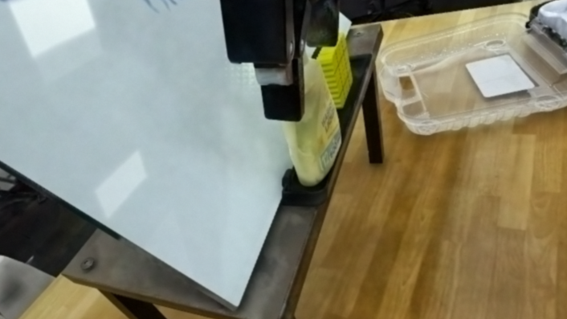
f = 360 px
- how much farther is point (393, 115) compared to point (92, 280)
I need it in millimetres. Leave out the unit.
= 408
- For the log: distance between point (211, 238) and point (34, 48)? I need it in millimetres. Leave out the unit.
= 160
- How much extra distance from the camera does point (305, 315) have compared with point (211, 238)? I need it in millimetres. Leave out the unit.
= 187
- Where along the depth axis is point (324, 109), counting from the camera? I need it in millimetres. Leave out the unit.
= 258
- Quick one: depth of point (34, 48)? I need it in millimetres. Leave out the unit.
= 215
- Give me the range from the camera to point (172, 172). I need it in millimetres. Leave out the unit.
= 225
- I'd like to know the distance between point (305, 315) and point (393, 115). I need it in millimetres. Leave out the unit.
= 396
